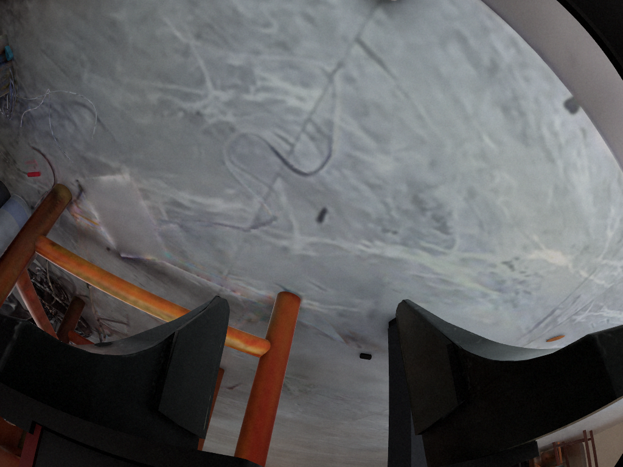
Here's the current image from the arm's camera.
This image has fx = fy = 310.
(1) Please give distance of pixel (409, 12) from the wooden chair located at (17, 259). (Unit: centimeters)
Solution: Best guess: 49.4 cm.
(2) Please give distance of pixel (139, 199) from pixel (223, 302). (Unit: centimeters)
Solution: Best guess: 29.6 cm.
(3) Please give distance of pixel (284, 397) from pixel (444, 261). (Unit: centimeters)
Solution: Best guess: 66.6 cm.
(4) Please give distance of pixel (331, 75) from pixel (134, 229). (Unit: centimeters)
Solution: Best guess: 34.1 cm.
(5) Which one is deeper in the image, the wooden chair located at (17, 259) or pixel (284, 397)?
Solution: I think pixel (284, 397).
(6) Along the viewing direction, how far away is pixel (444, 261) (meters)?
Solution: About 0.377 m from the camera.
